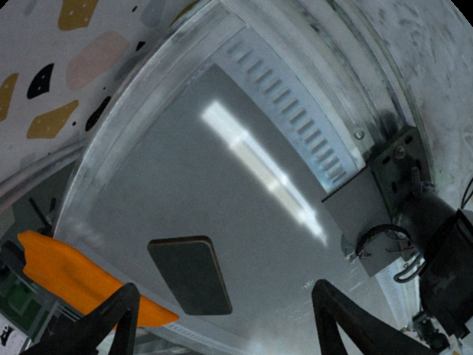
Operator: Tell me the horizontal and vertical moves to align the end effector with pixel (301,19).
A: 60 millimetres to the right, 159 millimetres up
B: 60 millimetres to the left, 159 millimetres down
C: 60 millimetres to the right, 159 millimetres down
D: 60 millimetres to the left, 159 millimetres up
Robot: A
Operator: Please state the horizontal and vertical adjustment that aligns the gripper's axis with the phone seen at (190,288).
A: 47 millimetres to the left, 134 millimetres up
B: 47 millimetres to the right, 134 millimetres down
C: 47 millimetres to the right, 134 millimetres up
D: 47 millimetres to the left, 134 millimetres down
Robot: D
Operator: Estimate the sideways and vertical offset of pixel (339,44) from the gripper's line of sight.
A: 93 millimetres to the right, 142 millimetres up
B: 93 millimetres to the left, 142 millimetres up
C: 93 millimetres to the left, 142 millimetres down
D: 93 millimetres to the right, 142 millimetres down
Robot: A
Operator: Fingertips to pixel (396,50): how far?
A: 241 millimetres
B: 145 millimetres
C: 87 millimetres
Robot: A
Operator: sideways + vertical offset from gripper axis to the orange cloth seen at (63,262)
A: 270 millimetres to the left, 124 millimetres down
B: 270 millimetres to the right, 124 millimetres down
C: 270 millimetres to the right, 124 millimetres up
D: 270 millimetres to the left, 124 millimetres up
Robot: A
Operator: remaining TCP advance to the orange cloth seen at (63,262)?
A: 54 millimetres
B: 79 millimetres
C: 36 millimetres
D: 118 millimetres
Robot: D
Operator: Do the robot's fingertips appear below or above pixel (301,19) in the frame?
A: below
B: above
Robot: A
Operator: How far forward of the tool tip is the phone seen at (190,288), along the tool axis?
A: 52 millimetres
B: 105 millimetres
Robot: B
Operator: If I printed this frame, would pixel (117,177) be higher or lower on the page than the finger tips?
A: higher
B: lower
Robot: A
